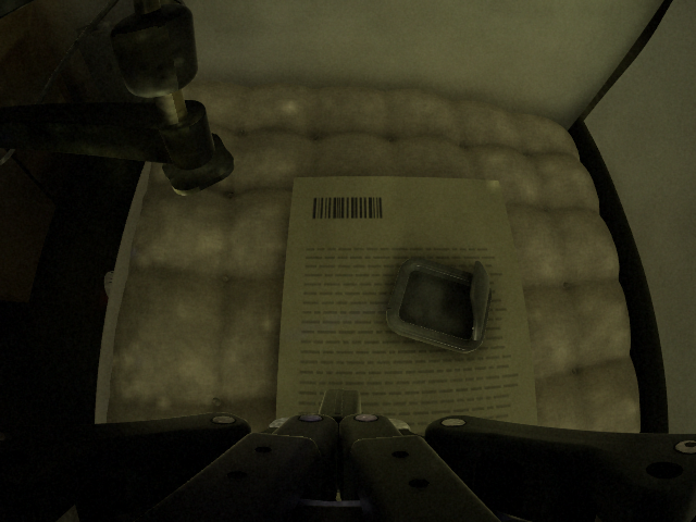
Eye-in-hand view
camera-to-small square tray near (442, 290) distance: 18.2cm.
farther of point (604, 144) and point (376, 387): Point (604, 144).
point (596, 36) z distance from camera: 23.1cm.
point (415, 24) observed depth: 25.2cm.
